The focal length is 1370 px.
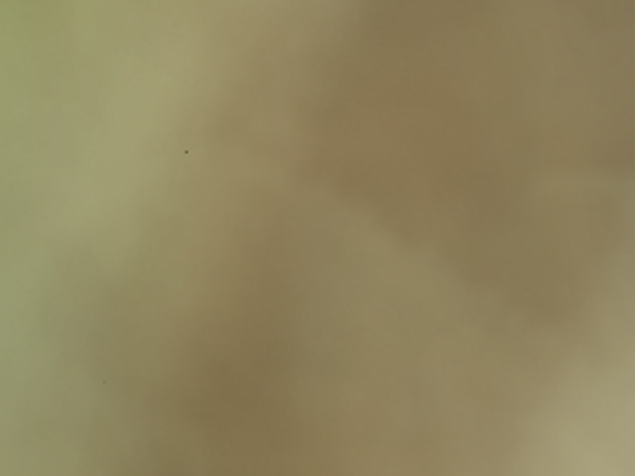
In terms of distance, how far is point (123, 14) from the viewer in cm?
22.6

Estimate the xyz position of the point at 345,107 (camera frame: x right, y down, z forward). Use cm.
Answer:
(0.4, -2.1, 21.5)

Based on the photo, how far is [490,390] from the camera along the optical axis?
0.675ft

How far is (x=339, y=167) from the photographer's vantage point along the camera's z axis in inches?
8.45

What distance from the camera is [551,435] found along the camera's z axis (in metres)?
0.203

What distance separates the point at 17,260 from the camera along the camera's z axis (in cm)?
22.6

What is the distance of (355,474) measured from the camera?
8.24 inches

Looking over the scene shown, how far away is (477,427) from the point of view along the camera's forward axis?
0.206 meters

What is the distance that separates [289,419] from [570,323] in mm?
45

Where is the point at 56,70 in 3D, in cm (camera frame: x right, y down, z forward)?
(-4.3, -2.8, 22.8)

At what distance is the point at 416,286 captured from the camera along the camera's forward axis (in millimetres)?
210

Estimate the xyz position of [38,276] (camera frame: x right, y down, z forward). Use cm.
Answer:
(-4.5, 0.6, 22.5)

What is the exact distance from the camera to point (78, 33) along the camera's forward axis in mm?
228

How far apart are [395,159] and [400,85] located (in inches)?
0.46
